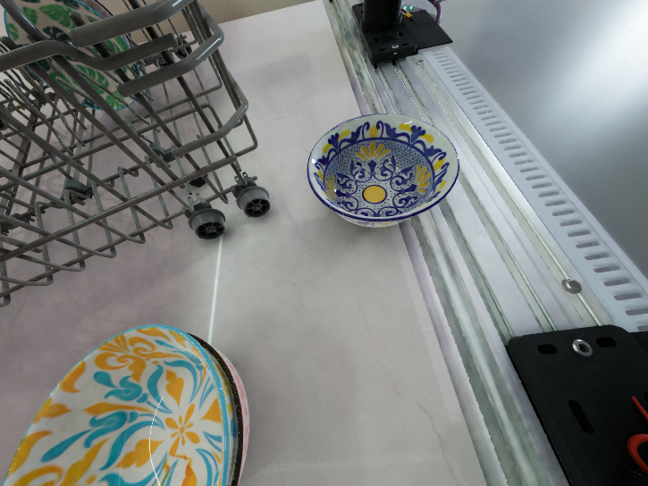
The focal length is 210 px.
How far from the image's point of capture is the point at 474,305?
169 millimetres

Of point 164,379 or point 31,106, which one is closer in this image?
point 164,379

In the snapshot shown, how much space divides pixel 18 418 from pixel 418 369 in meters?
0.338

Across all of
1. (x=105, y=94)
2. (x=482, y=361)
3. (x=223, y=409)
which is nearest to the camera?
(x=223, y=409)

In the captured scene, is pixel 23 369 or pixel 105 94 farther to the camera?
pixel 105 94

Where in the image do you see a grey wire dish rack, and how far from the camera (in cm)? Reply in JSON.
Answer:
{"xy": [158, 50], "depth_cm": 10.3}

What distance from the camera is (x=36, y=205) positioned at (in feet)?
0.652

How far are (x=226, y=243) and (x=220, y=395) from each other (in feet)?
0.520

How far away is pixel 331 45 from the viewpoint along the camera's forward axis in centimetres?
40.1

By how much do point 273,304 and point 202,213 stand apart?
114 millimetres

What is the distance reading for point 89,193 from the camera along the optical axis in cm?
23.1

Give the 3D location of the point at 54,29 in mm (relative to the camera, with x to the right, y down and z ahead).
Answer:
(-366, -288, 273)

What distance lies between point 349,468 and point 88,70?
1.932 ft

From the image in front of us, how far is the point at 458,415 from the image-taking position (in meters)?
0.141

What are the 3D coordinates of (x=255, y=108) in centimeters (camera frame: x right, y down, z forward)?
(-11.2, -21.5, 33.4)

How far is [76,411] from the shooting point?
11.3cm

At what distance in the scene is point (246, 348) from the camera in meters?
0.172

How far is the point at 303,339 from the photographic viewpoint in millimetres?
172
